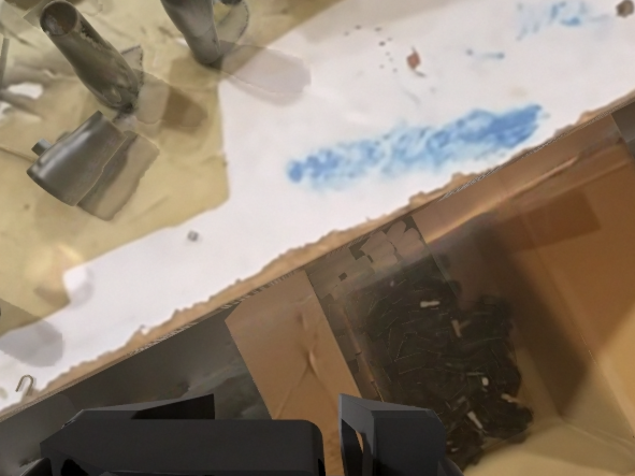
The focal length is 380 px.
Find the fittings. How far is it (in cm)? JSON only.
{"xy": [424, 304], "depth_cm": 62.0}
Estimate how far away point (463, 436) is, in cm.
61.7
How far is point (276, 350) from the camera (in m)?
0.452
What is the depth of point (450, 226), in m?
0.658
